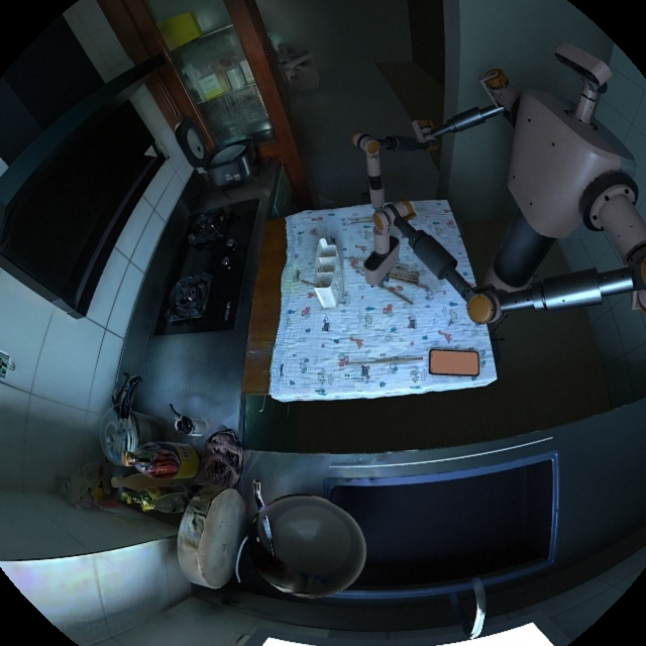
Q1. What distance separates the point at (434, 266) from the camera? No need to be exact.
A1. 55 centimetres

Q2. Tell me how far into the scene the rice cooker at (218, 168) sits, measured from the camera. No need to be exact.
A2. 126 centimetres

Q3. please estimate depth for the rag at (221, 449)
No need to be exact.
A3. 81 centimetres

Q4. Report the depth value at the pressure cooker at (118, 435). No need to be exact.
A4. 71 centimetres

Q5. Depth of the white utensil holder at (329, 278) from the viewer? No need to be exact.
A5. 89 centimetres

Q6. How much depth separates the point at (548, 144) from the point at (127, 447)? No need to be exact.
A6. 33 centimetres

